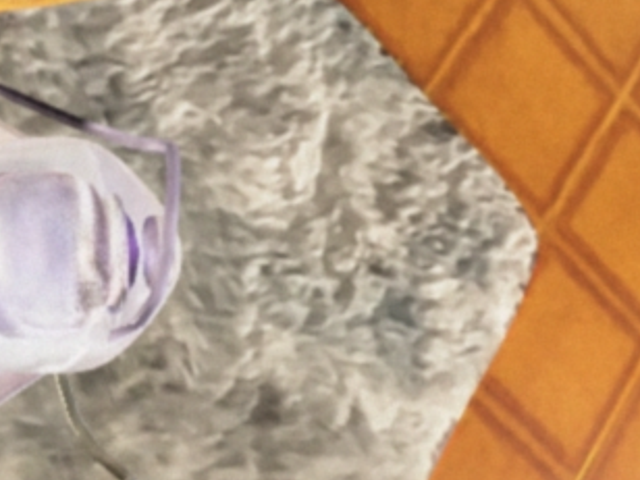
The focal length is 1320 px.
Operator: i need the depth for pixel (15,165)
1) 27 centimetres 2) 19 centimetres 3) 13 centimetres 4) 9 centimetres
Robot: 2) 19 centimetres
Operator: Now find how far pixel (622,7) is from pixel (15,165).
1) 70 centimetres 2) 308 centimetres 3) 147 centimetres
Robot: 3) 147 centimetres
Operator: Can you tell how far pixel (225,325) is from the camera?
1) 123 centimetres 2) 226 centimetres 3) 67 centimetres
Robot: 1) 123 centimetres
Operator: Tell me the distance from the camera to pixel (599,370).
1) 151 centimetres 2) 701 centimetres 3) 325 centimetres 4) 70 centimetres
Robot: 1) 151 centimetres
Operator: What depth would a depth sensor at the camera report for pixel (354,404)?
1) 75 centimetres 2) 130 centimetres 3) 44 centimetres
Robot: 2) 130 centimetres
Operator: What's the range from the camera to pixel (314,146)?
1) 564 centimetres 2) 130 centimetres 3) 271 centimetres 4) 1173 centimetres
Robot: 2) 130 centimetres
Operator: What is the distance between the camera and pixel (622,7)?
1) 348 centimetres 2) 517 centimetres 3) 235 centimetres 4) 158 centimetres
Robot: 4) 158 centimetres
Operator: How far back from the lens is pixel (427,142)?
1) 90 centimetres 2) 59 centimetres 3) 138 centimetres
Robot: 3) 138 centimetres
